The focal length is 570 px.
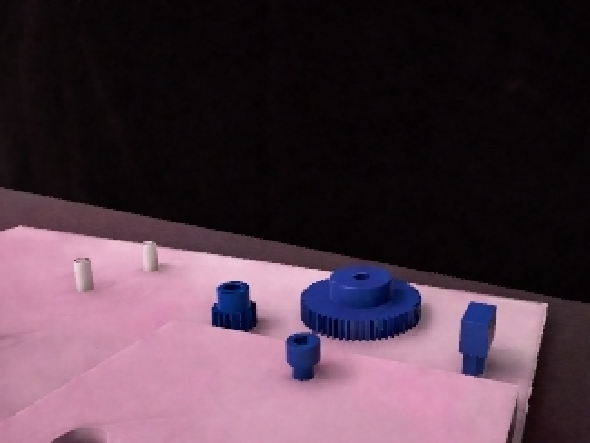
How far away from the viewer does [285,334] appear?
0.272 m

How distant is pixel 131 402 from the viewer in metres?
0.199

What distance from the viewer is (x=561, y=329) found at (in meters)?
0.276

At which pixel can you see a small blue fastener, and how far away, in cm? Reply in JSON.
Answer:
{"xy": [298, 358], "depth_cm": 20.1}

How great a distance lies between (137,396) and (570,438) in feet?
0.503

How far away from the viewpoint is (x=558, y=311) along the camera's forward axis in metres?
0.296

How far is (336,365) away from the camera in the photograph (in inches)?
8.41

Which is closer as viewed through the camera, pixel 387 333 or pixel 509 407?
pixel 509 407

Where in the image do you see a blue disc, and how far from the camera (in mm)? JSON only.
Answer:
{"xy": [336, 313], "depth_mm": 268}

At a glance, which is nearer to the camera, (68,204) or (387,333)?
(387,333)

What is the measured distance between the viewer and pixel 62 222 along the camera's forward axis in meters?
0.501

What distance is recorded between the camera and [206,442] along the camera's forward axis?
0.576ft

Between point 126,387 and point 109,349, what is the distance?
0.063m

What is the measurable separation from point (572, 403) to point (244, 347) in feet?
0.438

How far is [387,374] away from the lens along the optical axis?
20.5 centimetres

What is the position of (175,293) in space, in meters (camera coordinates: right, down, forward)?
(-0.064, 0.040, 0.327)

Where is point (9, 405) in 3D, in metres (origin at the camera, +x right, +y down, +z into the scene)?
(-0.103, 0.068, 0.228)

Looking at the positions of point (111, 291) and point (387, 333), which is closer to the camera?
point (387, 333)

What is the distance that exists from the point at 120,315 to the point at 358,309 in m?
0.120
